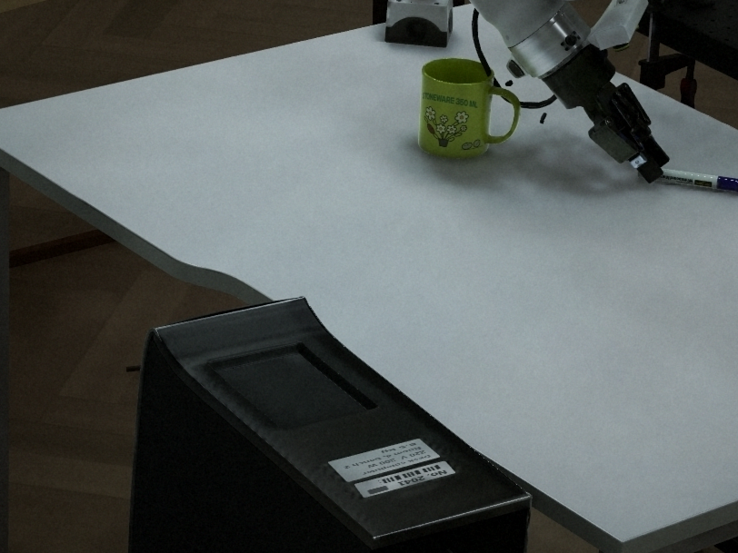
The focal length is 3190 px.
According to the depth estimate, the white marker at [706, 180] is 371 centimeters from the camera.
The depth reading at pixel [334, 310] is 337 centimeters.
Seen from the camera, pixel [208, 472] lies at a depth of 301 centimeters.
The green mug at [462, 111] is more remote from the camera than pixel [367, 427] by 80 centimeters.
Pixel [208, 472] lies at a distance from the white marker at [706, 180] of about 94 centimeters.
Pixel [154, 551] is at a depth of 314 centimeters.
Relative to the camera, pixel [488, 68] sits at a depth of 376 centimeters.
